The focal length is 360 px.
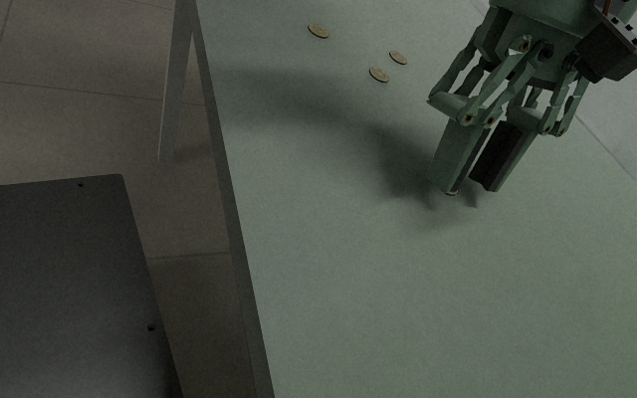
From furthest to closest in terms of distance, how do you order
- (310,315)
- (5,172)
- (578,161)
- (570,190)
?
(5,172) > (578,161) > (570,190) > (310,315)

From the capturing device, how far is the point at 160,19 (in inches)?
59.11

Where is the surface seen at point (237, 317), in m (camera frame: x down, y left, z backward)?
(0.300, 0.205, -0.904)

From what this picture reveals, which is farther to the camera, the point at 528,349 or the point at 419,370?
the point at 528,349

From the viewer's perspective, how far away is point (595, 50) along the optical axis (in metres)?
0.186

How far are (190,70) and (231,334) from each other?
3.339 feet

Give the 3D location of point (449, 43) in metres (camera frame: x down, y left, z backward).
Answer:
(-0.218, -0.183, -0.500)

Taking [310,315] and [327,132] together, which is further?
[327,132]

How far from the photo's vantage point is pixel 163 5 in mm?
1568

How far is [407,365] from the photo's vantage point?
18.3 cm

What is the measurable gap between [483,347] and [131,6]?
1.769 metres

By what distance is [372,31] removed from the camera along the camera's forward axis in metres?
0.417

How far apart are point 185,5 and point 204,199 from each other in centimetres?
52.6

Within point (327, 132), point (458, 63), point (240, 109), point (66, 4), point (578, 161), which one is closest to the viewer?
point (458, 63)

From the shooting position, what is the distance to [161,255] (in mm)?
921

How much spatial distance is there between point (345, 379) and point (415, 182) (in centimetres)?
16.0

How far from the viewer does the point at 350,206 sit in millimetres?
234

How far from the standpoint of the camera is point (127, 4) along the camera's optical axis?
1.473 meters

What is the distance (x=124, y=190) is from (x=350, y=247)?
0.493 meters

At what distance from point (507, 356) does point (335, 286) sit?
114 millimetres

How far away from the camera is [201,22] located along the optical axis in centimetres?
28.9

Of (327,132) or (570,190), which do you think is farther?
(570,190)

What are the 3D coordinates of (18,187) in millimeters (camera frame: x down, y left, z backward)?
(-16, 431, -514)
